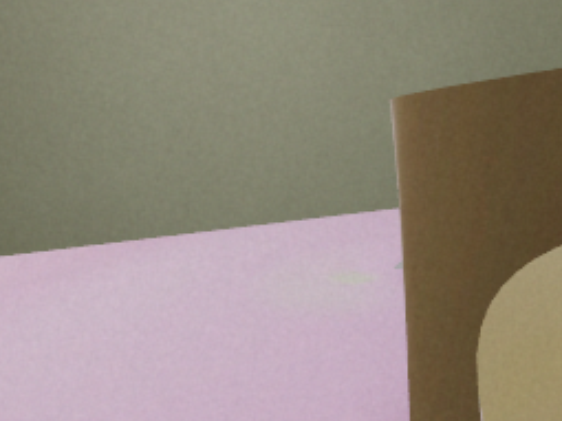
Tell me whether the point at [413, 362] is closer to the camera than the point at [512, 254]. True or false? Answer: false
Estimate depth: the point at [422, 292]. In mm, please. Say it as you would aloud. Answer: eighty-five millimetres
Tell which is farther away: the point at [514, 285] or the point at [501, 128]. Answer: the point at [501, 128]
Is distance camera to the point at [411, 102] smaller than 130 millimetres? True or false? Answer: true
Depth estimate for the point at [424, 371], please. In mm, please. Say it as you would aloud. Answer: eighty-eight millimetres
